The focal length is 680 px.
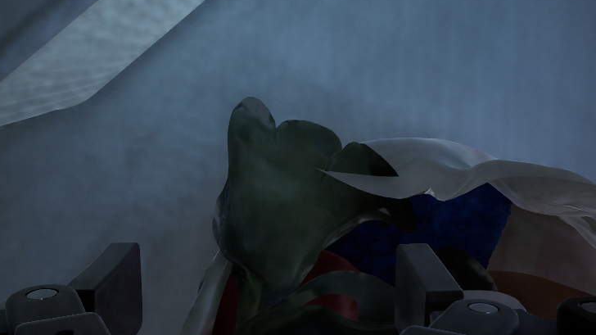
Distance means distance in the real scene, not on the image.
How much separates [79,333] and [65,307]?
0.072 feet

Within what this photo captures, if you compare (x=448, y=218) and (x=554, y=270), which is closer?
(x=448, y=218)

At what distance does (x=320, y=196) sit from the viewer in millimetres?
232

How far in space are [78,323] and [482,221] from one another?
21.6 centimetres

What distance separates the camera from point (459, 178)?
21.2cm

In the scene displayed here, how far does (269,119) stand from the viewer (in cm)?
23.7

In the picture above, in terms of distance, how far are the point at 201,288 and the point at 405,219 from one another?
0.255 feet

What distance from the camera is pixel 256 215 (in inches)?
9.20

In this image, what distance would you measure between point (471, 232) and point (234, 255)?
0.348 feet

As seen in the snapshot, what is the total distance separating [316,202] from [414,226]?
0.111ft

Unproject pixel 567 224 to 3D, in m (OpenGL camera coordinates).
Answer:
(0.126, -0.026, -0.318)

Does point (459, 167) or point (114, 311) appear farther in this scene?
point (459, 167)

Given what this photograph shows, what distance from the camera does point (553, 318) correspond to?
248 millimetres

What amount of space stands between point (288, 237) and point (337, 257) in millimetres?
30

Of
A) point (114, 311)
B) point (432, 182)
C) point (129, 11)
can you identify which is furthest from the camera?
point (432, 182)

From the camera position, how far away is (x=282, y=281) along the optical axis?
231 millimetres

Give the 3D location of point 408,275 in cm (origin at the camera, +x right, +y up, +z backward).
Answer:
(2.4, -2.3, -14.6)

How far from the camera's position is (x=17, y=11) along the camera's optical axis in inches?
4.87

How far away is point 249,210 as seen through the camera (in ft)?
0.770

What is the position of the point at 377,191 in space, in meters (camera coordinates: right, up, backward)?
(0.025, -0.008, -0.217)

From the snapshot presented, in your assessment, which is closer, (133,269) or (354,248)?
(133,269)

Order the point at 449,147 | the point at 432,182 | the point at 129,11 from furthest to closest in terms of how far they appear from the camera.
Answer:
1. the point at 449,147
2. the point at 432,182
3. the point at 129,11

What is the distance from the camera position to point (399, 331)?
160 millimetres
